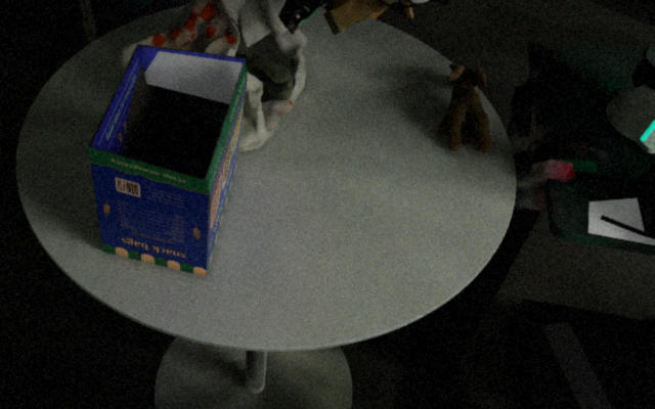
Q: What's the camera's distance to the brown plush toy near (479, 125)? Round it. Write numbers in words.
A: One hundred nineteen centimetres
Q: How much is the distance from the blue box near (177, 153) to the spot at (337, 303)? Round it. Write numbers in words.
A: Forty centimetres
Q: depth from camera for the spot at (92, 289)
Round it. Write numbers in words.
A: Ninety-four centimetres
